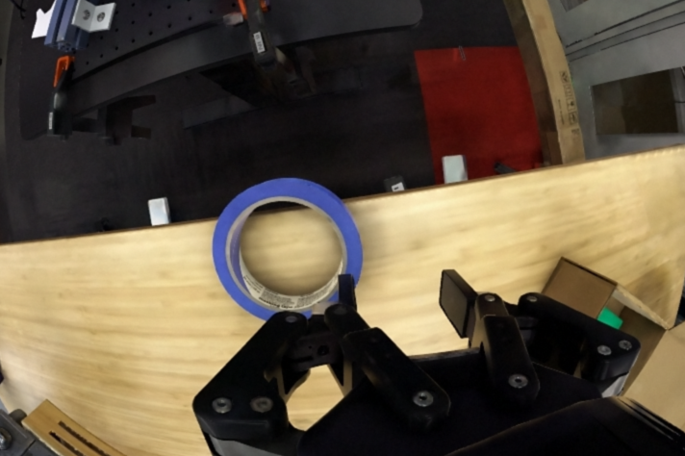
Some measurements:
How far past the fingertips, in the pointing direction, is the blue masking tape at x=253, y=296?
A. 26 mm
B. 40 mm
C. 61 mm
D. 92 mm
-> B
camera view, up or down, to get the fingers pointed at the surface at x=415, y=216
A. up
B. down
-> A
How far should you strafe to line up with the blue masking tape?
A. left by 90 mm
B. right by 90 mm
-> A
which way to nudge the arm for the surface at x=450, y=247, left or right
A. left
B. right
-> B
What is the remaining forward travel for the fingers to reach the surface at x=372, y=224?
A. 65 mm
B. 14 mm
C. 30 mm
-> A
L/R offset to the surface at x=372, y=224 from the tips, in mm?
-> left by 6 mm
Which direction, up or down in its own view, must the hand go to point right at the blue masking tape?
A. down
B. up
-> A
Looking at the wrist camera feed, what's the up/down separation between the surface at x=372, y=224 and the gripper's pointing line, in mm?
-> up by 20 mm
